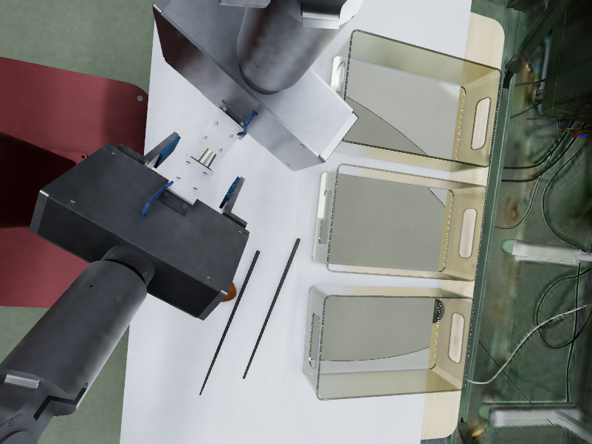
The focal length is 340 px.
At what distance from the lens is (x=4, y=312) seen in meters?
0.979

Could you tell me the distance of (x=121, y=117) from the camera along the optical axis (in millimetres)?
768

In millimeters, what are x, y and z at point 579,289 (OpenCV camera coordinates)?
(1268, 305, 1527)

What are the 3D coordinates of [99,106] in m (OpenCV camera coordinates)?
(-0.431, -0.251, 0.756)

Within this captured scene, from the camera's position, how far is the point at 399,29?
1.899 ft

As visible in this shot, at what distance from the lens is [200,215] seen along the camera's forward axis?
0.301 m

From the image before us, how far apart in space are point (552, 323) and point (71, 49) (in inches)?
81.91

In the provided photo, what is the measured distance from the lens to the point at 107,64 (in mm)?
1051

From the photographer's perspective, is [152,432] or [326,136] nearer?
[326,136]

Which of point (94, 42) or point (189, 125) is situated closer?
point (189, 125)

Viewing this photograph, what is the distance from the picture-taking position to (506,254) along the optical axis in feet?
4.676

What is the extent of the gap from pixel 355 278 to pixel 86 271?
17.04 inches

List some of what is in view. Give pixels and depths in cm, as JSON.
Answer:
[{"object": "smoky plastic basket", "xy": [408, 223], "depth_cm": 59.5}, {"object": "black chopstick", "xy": [251, 270], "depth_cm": 52.3}]

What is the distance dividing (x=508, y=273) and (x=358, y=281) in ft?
3.817

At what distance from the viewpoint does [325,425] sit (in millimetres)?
564

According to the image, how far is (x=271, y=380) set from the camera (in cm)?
53.9

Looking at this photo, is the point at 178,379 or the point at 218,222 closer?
the point at 218,222

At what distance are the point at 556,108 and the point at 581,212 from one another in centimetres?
50.5
